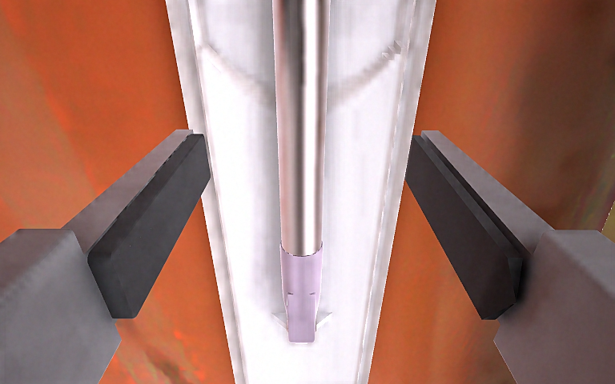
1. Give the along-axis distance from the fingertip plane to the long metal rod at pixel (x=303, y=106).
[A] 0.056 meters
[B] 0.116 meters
[A]
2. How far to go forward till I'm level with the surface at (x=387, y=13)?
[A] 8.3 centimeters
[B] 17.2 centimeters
[A]
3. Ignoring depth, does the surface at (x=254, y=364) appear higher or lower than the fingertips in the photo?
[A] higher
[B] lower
[B]
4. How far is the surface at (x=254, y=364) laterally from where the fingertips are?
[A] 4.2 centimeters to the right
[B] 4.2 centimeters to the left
[B]
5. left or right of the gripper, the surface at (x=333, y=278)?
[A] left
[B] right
[B]
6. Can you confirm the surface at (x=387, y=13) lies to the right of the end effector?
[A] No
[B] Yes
[B]
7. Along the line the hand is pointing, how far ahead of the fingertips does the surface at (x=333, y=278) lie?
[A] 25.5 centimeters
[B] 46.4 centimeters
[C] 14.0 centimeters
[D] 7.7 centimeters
[D]
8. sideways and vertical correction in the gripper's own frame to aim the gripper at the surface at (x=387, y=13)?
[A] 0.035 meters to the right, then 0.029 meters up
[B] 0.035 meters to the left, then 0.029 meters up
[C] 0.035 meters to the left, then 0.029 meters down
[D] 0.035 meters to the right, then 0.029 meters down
[A]
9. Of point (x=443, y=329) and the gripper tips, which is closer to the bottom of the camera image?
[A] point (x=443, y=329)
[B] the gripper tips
[A]
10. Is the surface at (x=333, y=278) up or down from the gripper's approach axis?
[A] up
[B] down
[B]
